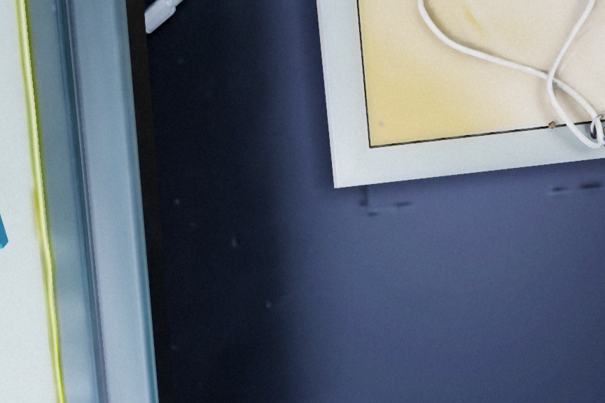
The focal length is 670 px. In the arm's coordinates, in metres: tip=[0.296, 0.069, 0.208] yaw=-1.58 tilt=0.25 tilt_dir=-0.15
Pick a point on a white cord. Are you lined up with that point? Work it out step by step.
White cord: pixel (420, 5)
Spot straight below the gripper: (293, 97)
Gap right in the picture: about 0.069 m
Gap up in the picture: about 0.042 m
Picture right, in the arm's axes = (cos(yaw), sin(yaw)) = (cos(-1.58), sin(-1.58)) = (-0.009, -1.000)
Picture up, in the arm's axes = (-sin(yaw), cos(yaw)) = (1.000, -0.009)
Move = gap right * picture right + gap up * picture up = 0.069 * (-0.009, -1.000) + 0.042 * (1.000, -0.009) = (0.041, -0.069) m
New position = tip + move = (0.296, 0.069) + (0.041, -0.069) = (0.337, 0.000) m
Length of the move = sqrt(0.041^2 + (-0.069)^2) = 0.080 m
Lined up (within 0.02 m)? 0.080 >= 0.02, so no
